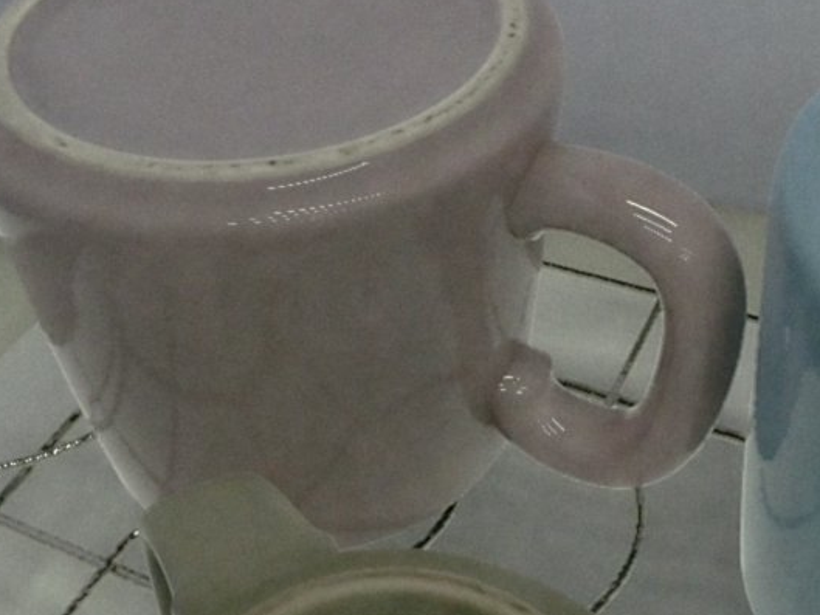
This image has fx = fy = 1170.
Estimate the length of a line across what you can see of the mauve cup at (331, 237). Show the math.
Real size: about 9.4 cm
Edges: (60, 368), (559, 128)
Size in the image = sqrt((559 - 60)^2 + (368 - 128)^2) = 554 px
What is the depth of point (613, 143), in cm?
40.4
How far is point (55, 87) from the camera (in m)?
0.190
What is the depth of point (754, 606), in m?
0.212
